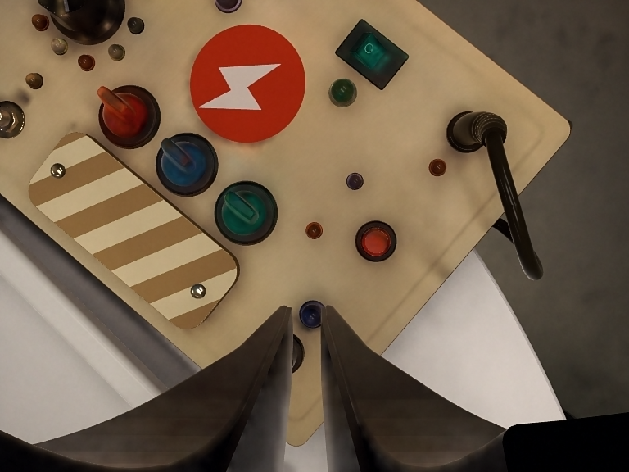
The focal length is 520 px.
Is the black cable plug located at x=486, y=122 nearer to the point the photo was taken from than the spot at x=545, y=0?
yes

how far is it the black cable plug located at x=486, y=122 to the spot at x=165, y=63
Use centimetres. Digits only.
11.5

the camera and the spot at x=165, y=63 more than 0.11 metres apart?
yes

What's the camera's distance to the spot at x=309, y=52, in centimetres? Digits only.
18.2

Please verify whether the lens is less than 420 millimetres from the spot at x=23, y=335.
yes

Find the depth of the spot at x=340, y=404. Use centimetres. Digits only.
6.6

